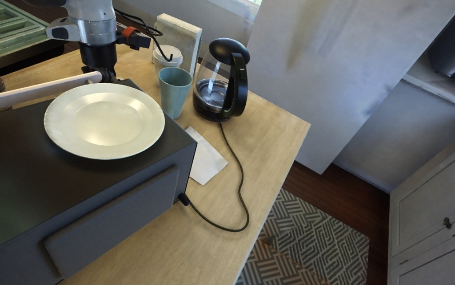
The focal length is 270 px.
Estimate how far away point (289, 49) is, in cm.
158.6
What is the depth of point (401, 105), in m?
1.679
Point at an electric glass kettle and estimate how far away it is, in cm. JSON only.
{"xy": [223, 59], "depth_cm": 69.2}
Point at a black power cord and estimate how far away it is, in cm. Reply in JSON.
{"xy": [247, 211], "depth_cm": 62.6}
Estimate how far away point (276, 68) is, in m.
1.690
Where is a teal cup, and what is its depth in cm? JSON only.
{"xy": [175, 78], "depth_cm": 76.1}
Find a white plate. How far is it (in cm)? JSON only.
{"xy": [113, 115], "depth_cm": 44.3}
